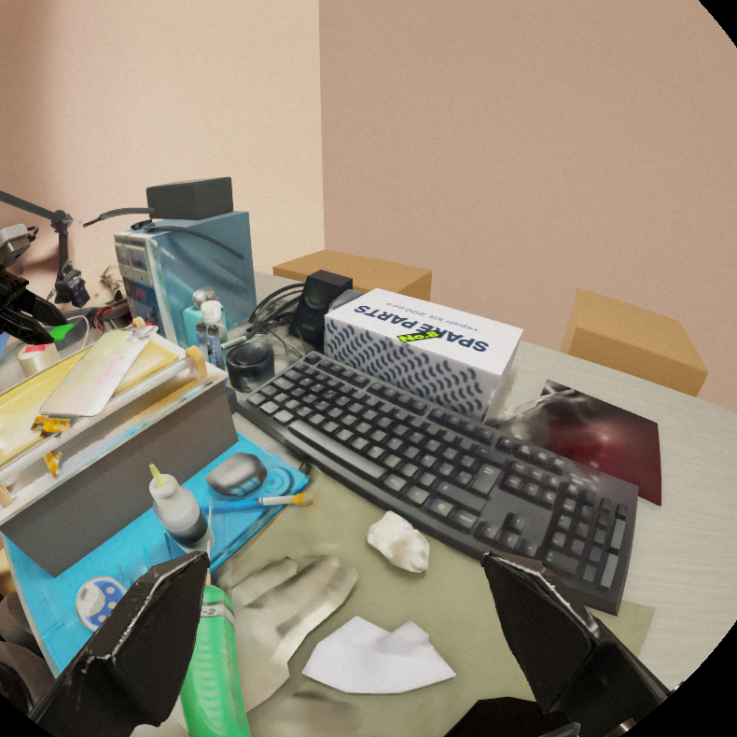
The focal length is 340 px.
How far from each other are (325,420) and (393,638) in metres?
0.235

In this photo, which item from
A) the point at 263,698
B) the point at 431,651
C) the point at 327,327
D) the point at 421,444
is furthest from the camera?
the point at 327,327

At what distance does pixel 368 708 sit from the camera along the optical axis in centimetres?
14.6

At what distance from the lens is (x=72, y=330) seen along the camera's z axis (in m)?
0.496

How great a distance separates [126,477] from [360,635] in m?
0.226

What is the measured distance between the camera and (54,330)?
260 mm

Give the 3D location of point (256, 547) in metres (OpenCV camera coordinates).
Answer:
(-0.091, 0.154, 0.250)

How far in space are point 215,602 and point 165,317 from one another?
0.421 meters

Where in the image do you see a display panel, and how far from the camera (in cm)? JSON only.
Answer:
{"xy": [97, 380], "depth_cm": 22.9}

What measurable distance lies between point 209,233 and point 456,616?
58.4 cm

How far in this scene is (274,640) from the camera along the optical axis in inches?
7.12

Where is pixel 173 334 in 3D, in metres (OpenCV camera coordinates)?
(-0.310, -0.049, 0.478)

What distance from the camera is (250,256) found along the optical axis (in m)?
0.572

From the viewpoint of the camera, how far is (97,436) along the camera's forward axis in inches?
8.35

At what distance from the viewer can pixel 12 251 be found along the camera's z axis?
0.596 feet

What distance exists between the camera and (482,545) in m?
0.248

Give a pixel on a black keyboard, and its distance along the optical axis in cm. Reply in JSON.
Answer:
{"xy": [415, 468], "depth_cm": 31.2}

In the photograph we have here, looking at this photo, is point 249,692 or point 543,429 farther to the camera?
point 543,429

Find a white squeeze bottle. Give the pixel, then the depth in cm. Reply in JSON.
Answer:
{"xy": [188, 530], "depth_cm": 20.8}

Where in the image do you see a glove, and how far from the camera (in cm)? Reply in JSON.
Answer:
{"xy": [289, 598], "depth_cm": 20.7}

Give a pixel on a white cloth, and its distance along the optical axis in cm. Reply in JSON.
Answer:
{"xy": [363, 646], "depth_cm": 18.3}

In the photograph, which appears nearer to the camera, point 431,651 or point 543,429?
point 431,651
